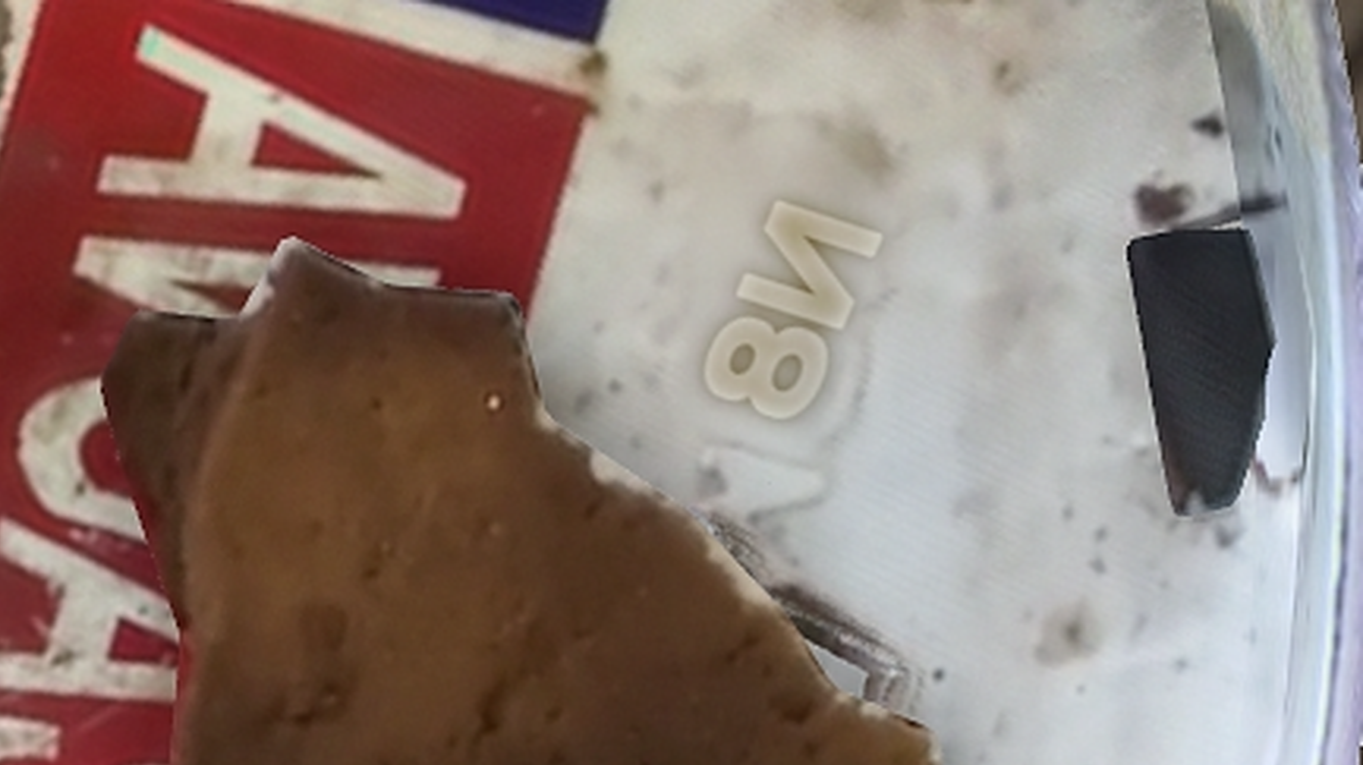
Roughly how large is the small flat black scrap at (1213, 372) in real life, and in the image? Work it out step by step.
True size ≈ 3.1 cm
Edges: (1189, 229), (1236, 500)
Size in the image = √((1236 − 1189)² + (500 − 229)²) = 275 px
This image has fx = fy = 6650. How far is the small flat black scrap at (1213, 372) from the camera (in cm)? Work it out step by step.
Distance = focal length × true size ÷ size in the image = 6650 × 3.1 ÷ 275 = 75.0 cm
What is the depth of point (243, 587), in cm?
74.3
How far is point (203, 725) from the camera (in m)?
0.743
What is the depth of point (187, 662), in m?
0.745
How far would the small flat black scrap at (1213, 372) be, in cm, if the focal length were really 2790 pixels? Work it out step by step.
Distance = focal length × true size ÷ size in the image = 2790 × 3.1 ÷ 275 = 31.5 cm
